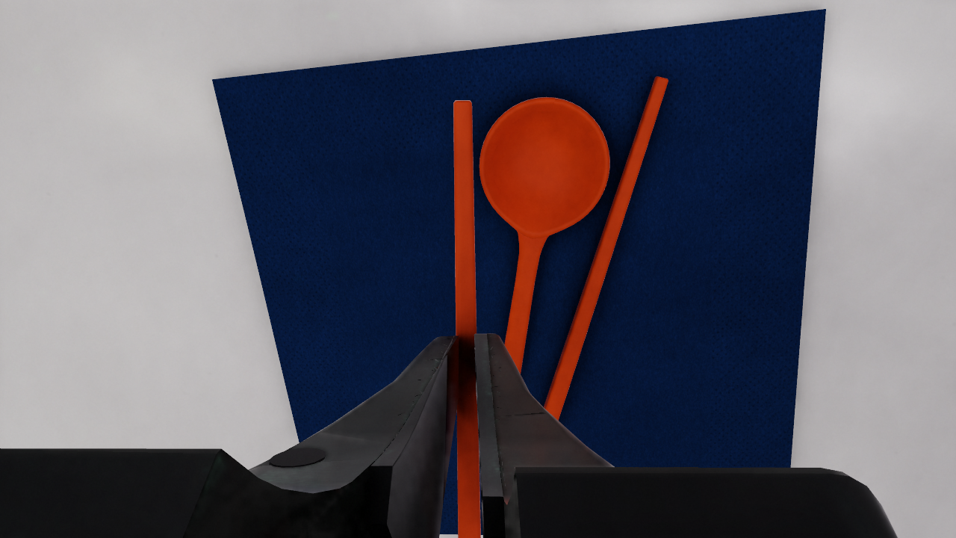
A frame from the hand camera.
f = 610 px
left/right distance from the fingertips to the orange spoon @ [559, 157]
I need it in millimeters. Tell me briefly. Best guess: 30 mm right.
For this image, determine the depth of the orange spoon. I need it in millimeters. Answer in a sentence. The orange spoon sits about 205 mm away.
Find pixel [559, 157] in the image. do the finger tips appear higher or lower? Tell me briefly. In the image, the finger tips appear lower than pixel [559, 157].
